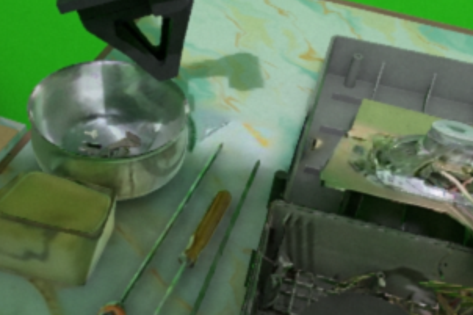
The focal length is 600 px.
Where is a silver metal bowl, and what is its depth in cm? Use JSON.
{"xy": [138, 97], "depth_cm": 52.7}
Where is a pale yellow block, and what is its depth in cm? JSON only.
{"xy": [61, 249], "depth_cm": 41.0}
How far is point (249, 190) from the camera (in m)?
0.491
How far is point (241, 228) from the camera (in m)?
0.463
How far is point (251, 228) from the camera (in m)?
0.463
